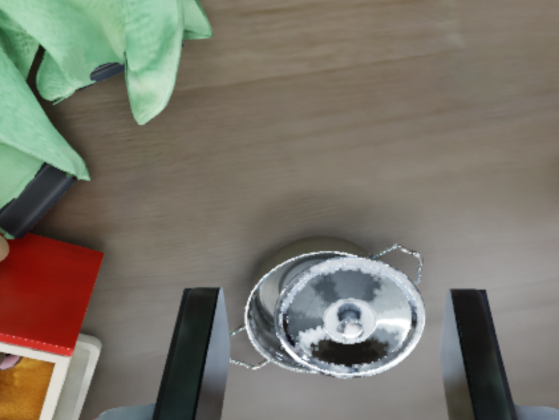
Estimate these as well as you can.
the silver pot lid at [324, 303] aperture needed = 0.097m
